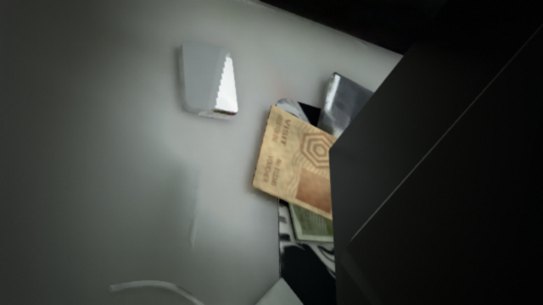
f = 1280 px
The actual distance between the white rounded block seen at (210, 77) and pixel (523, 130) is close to 39.2 cm.
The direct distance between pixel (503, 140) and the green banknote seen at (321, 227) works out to 32.6 cm.
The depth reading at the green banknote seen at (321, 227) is 83.9 cm.
